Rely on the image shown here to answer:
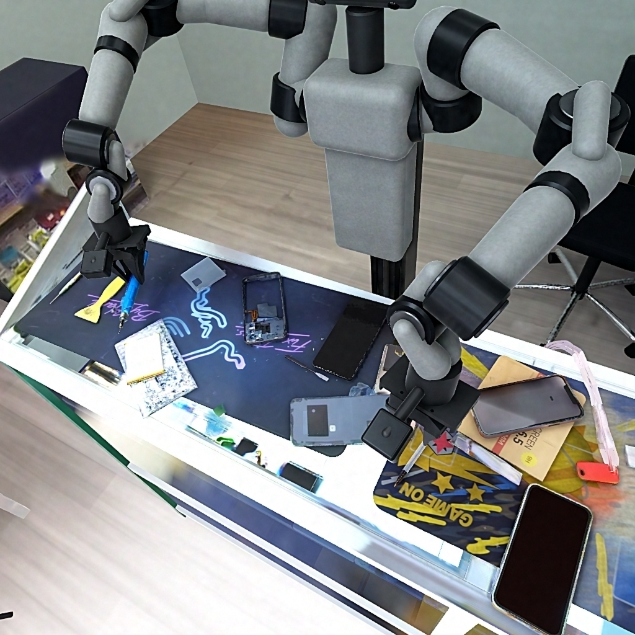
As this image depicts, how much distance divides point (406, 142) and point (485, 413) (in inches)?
18.27

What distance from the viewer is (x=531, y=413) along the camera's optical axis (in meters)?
0.677

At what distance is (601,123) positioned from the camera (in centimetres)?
48.9

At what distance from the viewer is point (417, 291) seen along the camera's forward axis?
18.46 inches

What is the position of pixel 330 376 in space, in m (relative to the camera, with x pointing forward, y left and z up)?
(0.771, -0.021, -0.095)

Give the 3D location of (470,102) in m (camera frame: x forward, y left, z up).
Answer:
(0.738, -0.239, 0.335)

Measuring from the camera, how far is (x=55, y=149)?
2294 millimetres

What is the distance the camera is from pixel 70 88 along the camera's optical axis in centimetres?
226.7

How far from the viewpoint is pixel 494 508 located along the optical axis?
0.617 metres

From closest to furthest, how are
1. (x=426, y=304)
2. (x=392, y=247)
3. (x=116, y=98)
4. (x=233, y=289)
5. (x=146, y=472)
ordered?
1. (x=426, y=304)
2. (x=116, y=98)
3. (x=233, y=289)
4. (x=392, y=247)
5. (x=146, y=472)

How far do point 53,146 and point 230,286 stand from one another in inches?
75.06

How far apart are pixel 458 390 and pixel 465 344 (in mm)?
244

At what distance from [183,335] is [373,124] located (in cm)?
49.5

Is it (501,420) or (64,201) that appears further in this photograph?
(64,201)

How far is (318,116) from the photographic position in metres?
0.836

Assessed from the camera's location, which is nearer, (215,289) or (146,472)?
(215,289)

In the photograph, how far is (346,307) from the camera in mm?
844
